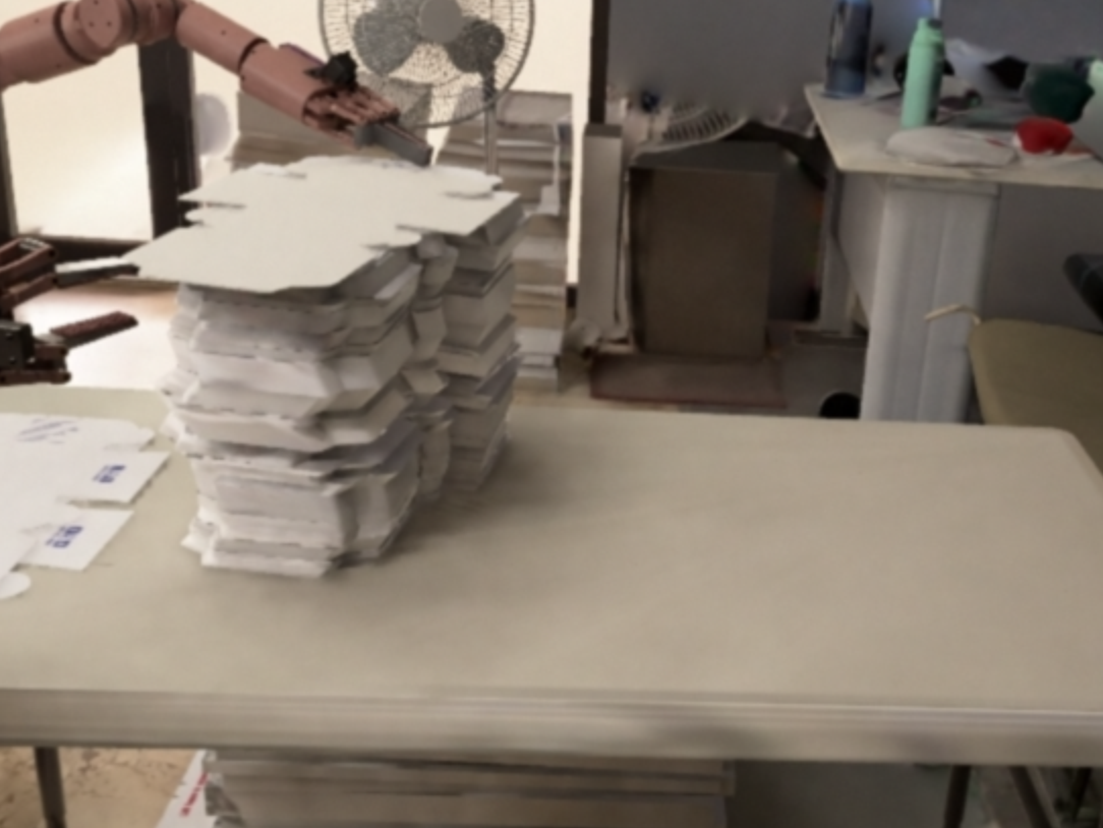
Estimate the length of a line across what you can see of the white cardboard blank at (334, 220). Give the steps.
Actual size ≈ 31.5 cm
Endpoints: (153, 240), (508, 202)
Apparent size = sqrt((508 - 153)^2 + (240 - 202)^2) = 357 px
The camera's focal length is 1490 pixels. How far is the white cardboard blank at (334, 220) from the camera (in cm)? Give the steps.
Depth = focal length * actual size / apparent size = 1490 * 31.5 / 357 = 131.5 cm
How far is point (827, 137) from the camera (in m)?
3.297
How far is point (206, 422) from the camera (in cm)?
121.0
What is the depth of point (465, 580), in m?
1.285
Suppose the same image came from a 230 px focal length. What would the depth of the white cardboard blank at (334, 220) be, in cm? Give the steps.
Depth = focal length * actual size / apparent size = 230 * 31.5 / 357 = 20.3 cm
